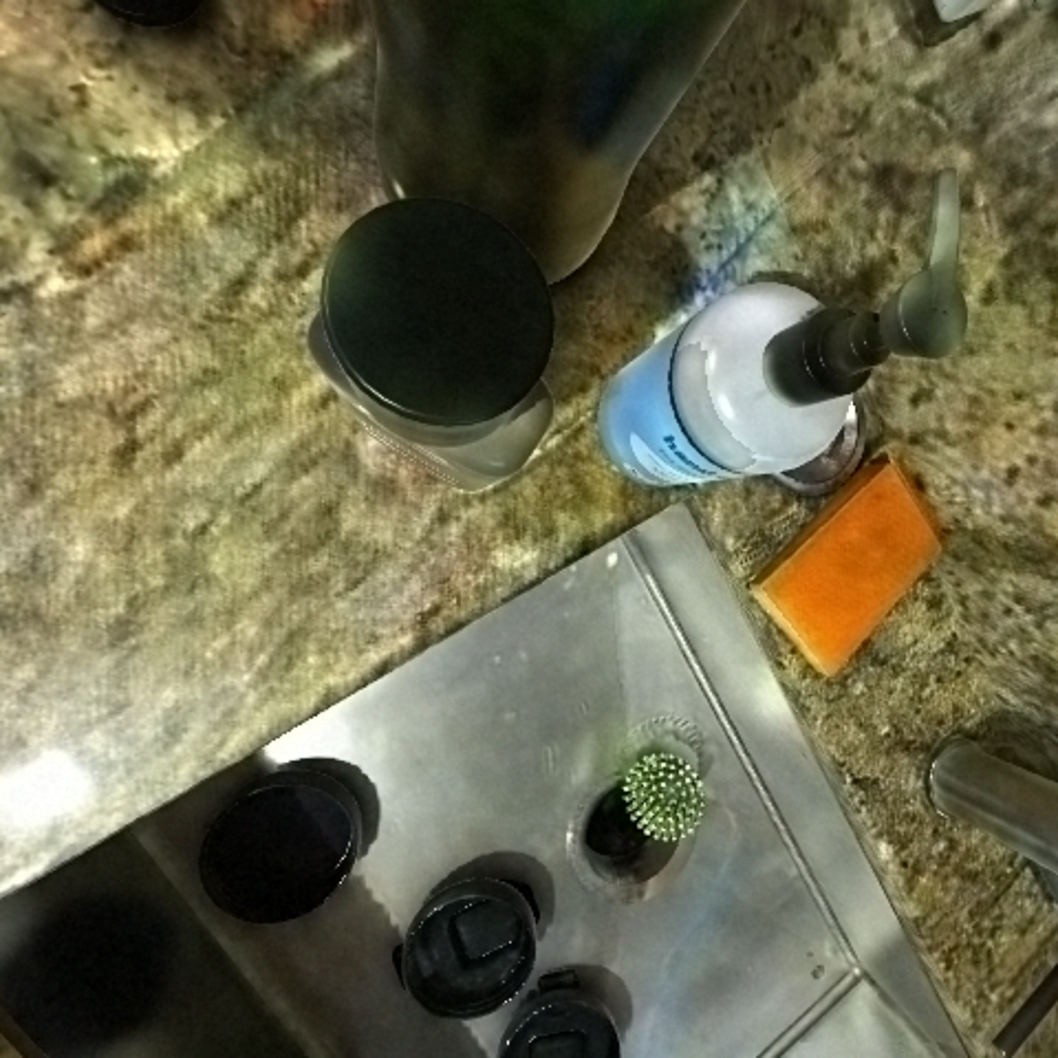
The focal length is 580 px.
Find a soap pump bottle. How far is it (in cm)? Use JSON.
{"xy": [704, 391], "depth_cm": 19.2}
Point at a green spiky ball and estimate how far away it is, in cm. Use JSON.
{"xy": [668, 779], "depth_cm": 47.2}
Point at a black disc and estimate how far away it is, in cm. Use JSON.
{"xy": [470, 975], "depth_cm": 43.3}
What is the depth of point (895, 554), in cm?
34.0
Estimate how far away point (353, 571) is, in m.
0.27
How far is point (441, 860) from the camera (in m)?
0.44
